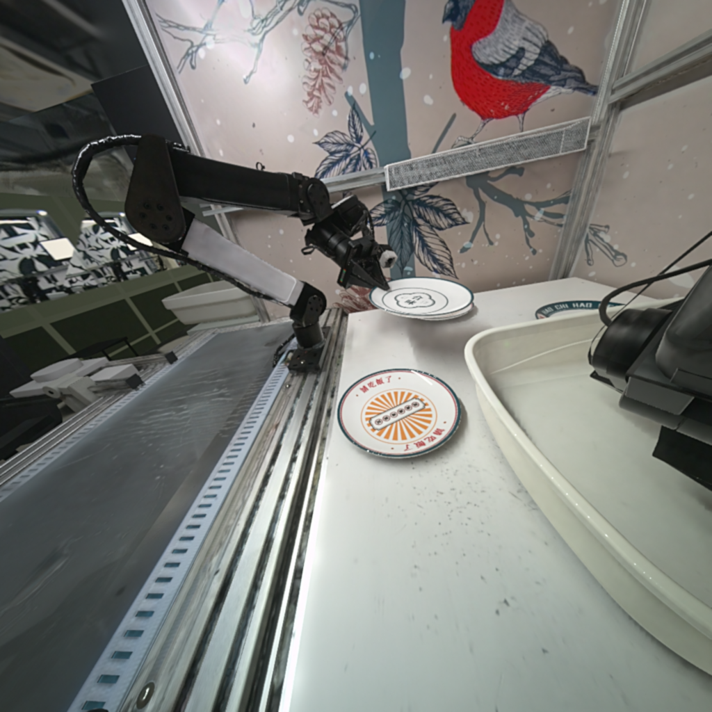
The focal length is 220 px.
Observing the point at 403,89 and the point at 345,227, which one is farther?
the point at 403,89

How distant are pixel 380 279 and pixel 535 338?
280 millimetres

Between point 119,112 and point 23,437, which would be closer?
point 119,112

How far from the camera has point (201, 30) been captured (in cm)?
50.9

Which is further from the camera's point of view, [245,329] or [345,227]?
[245,329]

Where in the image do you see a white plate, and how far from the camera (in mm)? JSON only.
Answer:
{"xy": [400, 295], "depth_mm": 438}

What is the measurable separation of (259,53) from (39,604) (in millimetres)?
1002

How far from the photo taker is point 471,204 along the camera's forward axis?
655 millimetres

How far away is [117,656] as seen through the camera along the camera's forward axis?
0.589 feet

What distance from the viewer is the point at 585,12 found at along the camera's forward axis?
0.473 meters

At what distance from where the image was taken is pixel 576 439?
25.7 cm

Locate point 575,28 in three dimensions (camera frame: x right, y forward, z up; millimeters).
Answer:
(474, 485, 707)

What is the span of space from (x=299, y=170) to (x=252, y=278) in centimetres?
44.2

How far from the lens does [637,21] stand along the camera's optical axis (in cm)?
45.8

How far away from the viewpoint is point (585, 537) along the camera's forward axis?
152 millimetres

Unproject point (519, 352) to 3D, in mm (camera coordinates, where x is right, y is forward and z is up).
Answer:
(248, 339, 5)

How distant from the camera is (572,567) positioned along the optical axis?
176mm

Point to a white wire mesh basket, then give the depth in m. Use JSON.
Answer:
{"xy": [514, 135], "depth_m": 0.492}

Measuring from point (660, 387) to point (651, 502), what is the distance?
23.2 centimetres
